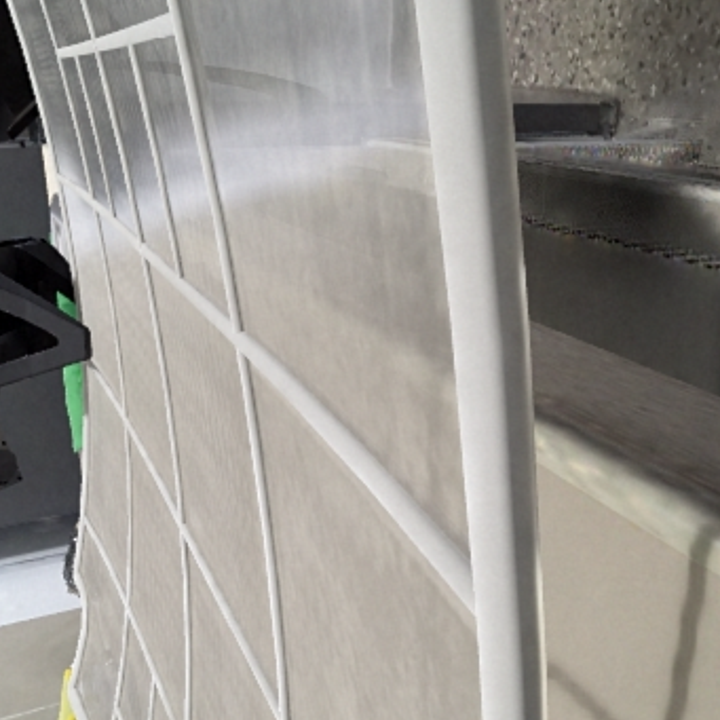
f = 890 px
**Question:** Between the spot at (3, 163) and the spot at (20, 106), what's closest to the camera? Return JSON.
**Answer:** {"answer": "spot at (20, 106)"}

**Question:** Less than 1.5 m from the camera: is that where the spot at (68, 716) is? Return JSON.
**Answer:** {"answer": true}

**Question:** What distance separates the spot at (543, 683) from the camera? (Unit: m) Return JSON.
**Answer:** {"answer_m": 0.070}

**Question:** The spot at (3, 96) vs the spot at (245, 351): how much deeper into the scene is the first? (Unit: m) Return JSON.
**Answer:** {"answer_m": 0.445}

**Question:** What's the camera depth reading for the spot at (484, 302)? (Unit: m) Return JSON.
**Answer:** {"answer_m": 0.059}

**Question:** How far do you reckon the spot at (3, 163) is from the spot at (68, 716)? (Unit: m) Return JSON.
**Answer:** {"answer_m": 0.692}

